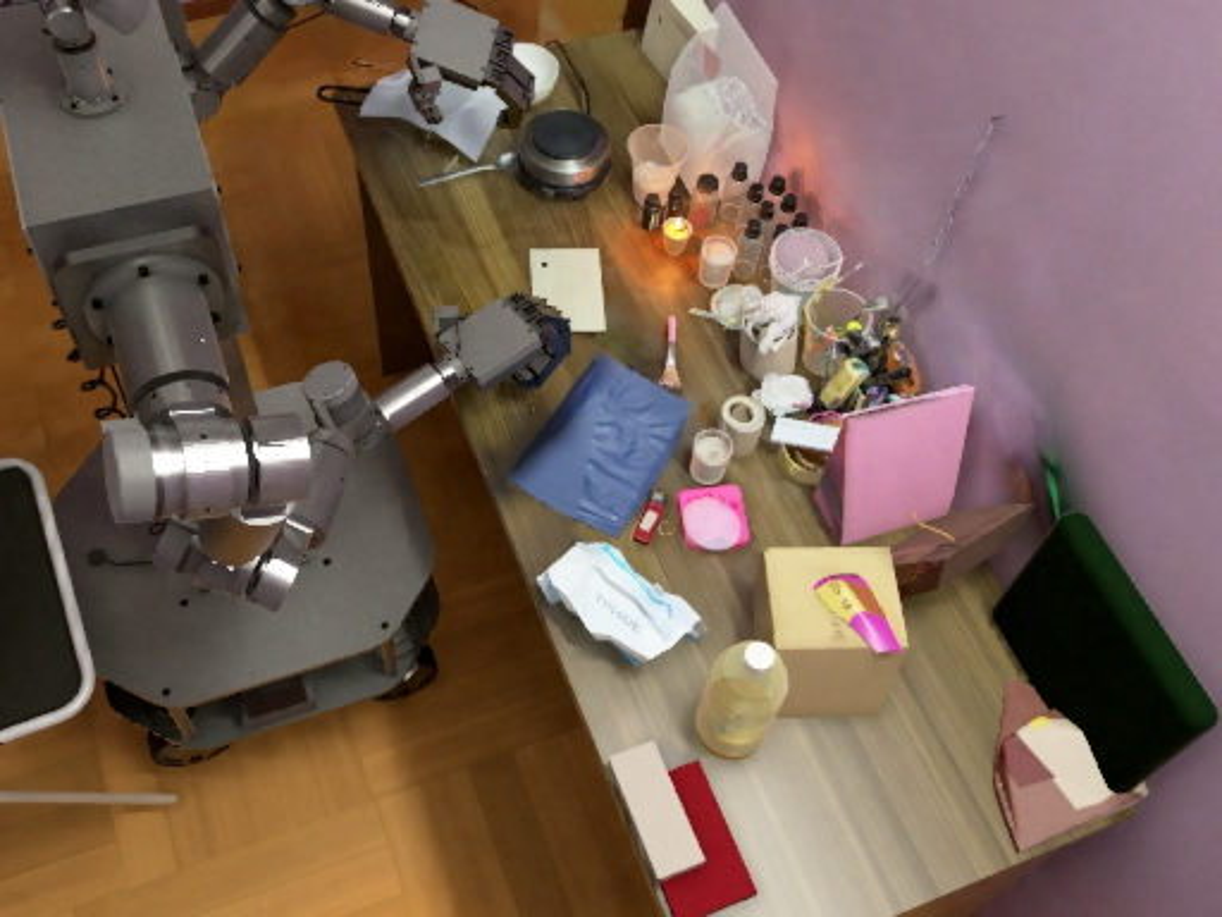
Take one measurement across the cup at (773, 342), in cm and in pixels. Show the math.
True span ~ 7.8 cm
Edge pixels: (739, 342), (796, 342)
Span in pixels = 796 - 739 = 57 px
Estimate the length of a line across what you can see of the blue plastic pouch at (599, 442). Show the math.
True span ~ 17.4 cm
Edge pixels: (551, 413), (658, 478)
Span in pixels = sqrt((658 - 551)**2 + (478 - 413)**2) = 125 px
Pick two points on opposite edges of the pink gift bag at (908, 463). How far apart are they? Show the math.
True span ~ 19.0 cm
Edge pixels: (816, 486), (961, 451)
Span in pixels = sqrt((961 - 816)**2 + (486 - 451)**2) = 149 px
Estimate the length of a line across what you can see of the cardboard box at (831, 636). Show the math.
True span ~ 20.6 cm
Edge pixels: (828, 547), (834, 716)
Span in pixels = sqrt((834 - 828)**2 + (716 - 547)**2) = 169 px
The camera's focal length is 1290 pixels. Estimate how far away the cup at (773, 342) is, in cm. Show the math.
Depth = focal length * true span / span in pixels = 1290 * 7.8 / 57 = 176.5 cm
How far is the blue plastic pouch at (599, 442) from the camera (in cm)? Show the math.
Depth = focal length * true span / span in pixels = 1290 * 17.4 / 125 = 179.6 cm
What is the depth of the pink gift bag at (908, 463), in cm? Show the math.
Depth = focal length * true span / span in pixels = 1290 * 19.0 / 149 = 164.5 cm
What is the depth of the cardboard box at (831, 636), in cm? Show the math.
Depth = focal length * true span / span in pixels = 1290 * 20.6 / 169 = 157.2 cm
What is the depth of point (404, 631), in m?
2.132
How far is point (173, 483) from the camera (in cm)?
111.9
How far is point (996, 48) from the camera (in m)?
1.396
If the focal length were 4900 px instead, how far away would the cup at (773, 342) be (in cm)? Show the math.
Depth = focal length * true span / span in pixels = 4900 * 7.8 / 57 = 670.5 cm
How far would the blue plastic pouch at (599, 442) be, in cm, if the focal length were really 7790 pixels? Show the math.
Depth = focal length * true span / span in pixels = 7790 * 17.4 / 125 = 1084.4 cm
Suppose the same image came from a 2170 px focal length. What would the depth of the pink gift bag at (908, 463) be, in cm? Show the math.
Depth = focal length * true span / span in pixels = 2170 * 19.0 / 149 = 276.7 cm
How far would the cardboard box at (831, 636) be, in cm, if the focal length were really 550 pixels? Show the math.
Depth = focal length * true span / span in pixels = 550 * 20.6 / 169 = 67.0 cm
